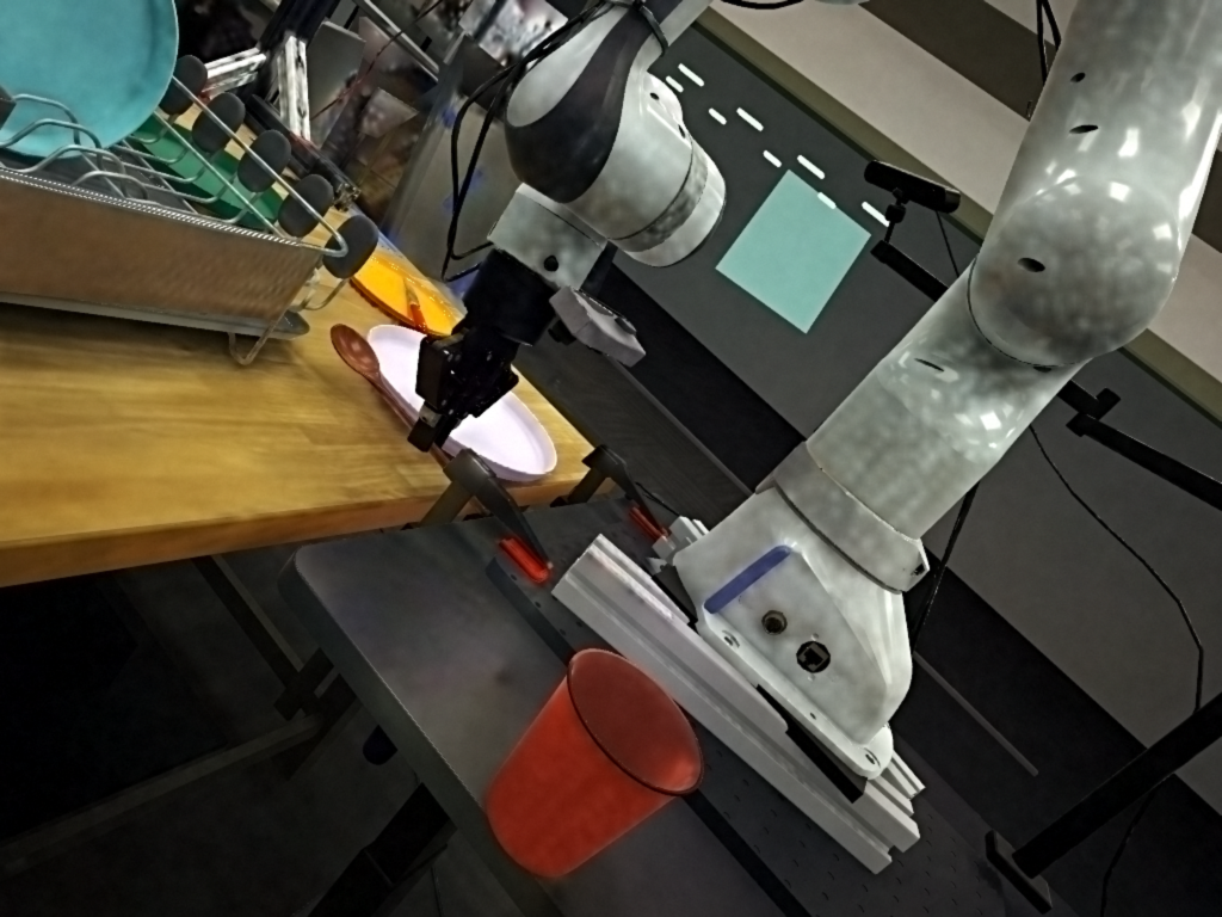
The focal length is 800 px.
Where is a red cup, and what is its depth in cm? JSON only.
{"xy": [545, 801], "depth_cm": 35.4}
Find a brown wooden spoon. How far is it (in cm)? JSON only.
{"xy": [339, 338], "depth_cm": 73.4}
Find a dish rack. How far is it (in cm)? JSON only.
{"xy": [105, 259], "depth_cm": 47.2}
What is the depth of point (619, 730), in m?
0.410
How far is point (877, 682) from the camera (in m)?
0.556
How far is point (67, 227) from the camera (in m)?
0.439
